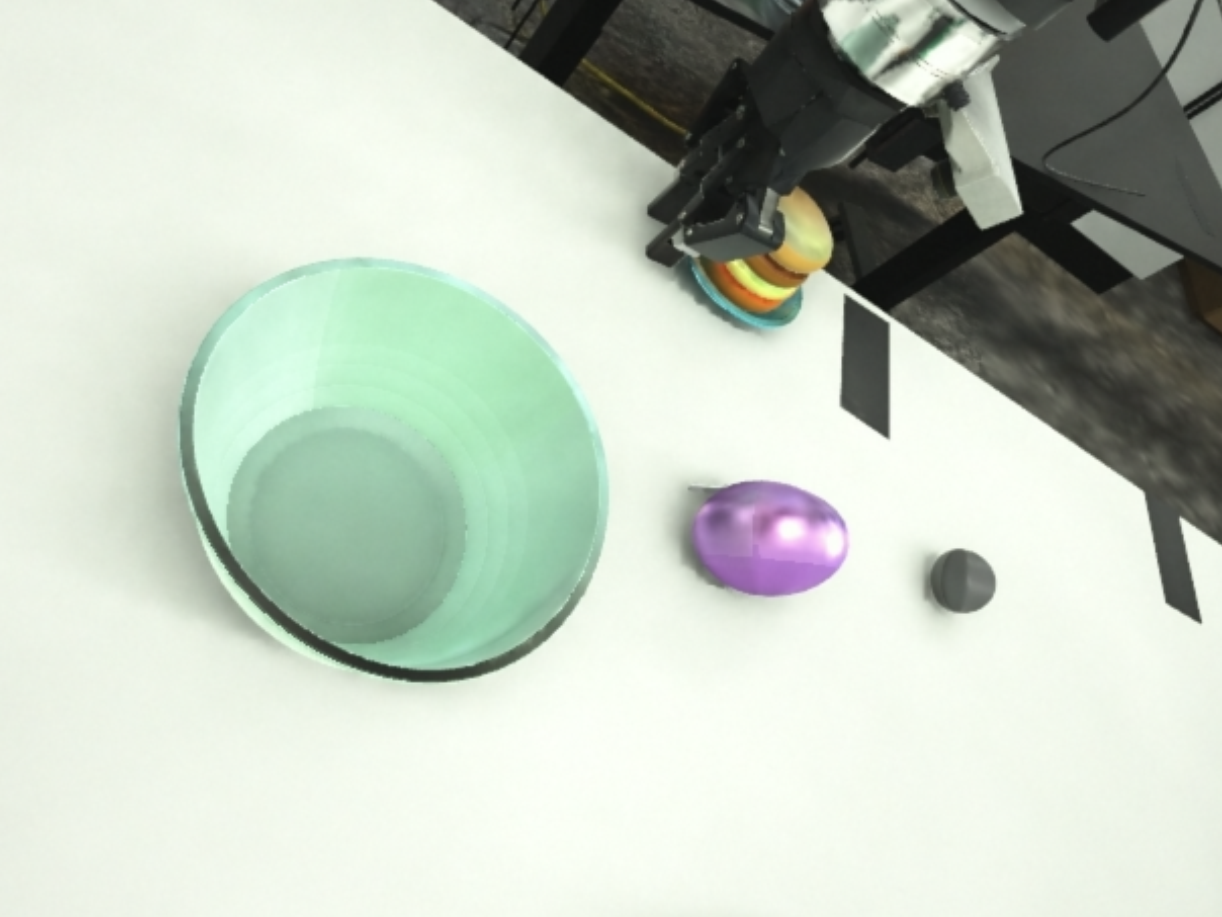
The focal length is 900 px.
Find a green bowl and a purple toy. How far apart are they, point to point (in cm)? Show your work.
Green bowl: at (411, 440), depth ≈ 41.0 cm
Purple toy: at (783, 547), depth ≈ 43.6 cm
Gap across the image ≈ 18.4 cm
Depth gap = 43.6 - 41.0 = 2.6 cm
Distance = √(gap across the image² + depth gap²) = √(18.4² + 2.6²) = 18.6 cm
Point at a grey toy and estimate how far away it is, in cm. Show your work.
Location: (974, 590)
Opposite edges: (963, 549), (963, 613)
Size in pixels = 613 - 549 = 64 px
Real size ≈ 3.9 cm
Distance = focal length · real size / size in pixels = 900 · 3.9 / 64 = 54.8 cm
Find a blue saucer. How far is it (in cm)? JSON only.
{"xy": [783, 312], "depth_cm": 59.1}
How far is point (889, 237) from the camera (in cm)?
235.3
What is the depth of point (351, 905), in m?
0.322
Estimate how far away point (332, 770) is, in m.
0.338
